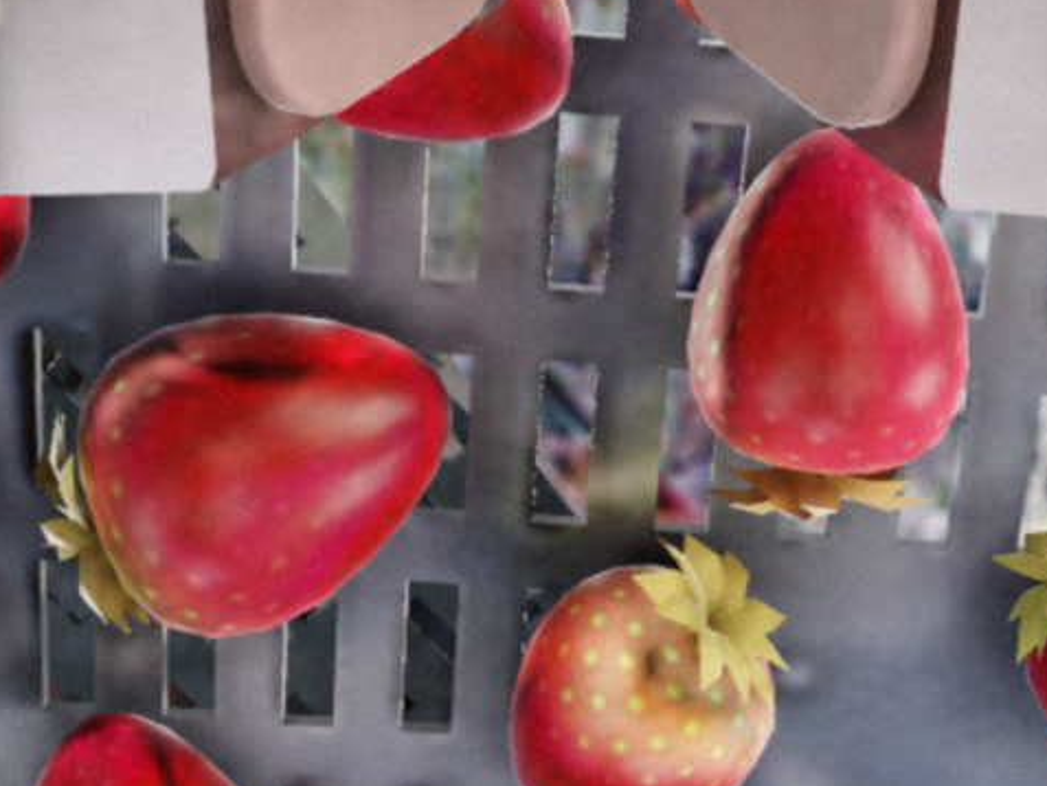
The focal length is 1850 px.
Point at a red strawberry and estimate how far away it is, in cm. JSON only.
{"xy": [782, 288], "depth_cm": 18.3}
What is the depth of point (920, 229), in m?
0.188
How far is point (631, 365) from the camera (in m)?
0.213
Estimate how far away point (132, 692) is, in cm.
22.5
